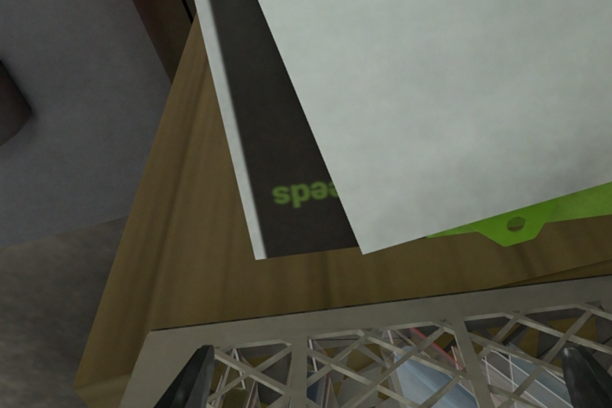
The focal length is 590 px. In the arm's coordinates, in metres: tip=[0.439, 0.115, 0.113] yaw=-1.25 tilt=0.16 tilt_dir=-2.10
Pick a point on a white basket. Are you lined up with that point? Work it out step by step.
White basket: pixel (286, 334)
Spot straight below the gripper: (369, 239)
Offset right in the picture ≈ -0.026 m
Offset up in the picture ≈ -0.070 m
Picture right, in the arm's axes = (cos(yaw), sin(yaw)) = (cos(-1.25), sin(-1.25)) = (0.315, -0.949)
Picture up, in the arm's axes = (-sin(yaw), cos(yaw)) = (0.949, 0.315)
Move = offset right · picture right + offset up · picture up = -0.026 · (0.315, -0.949) + (-0.070) · (0.949, 0.315) = (-0.075, 0.003) m
Target = tip + move = (0.439, 0.115) + (-0.075, 0.003) = (0.364, 0.118) m
Distance to move = √((-0.075)² + 0.003²) = 0.075 m
Lined up (within 0.02 m)? 0.075 ≥ 0.02, so no
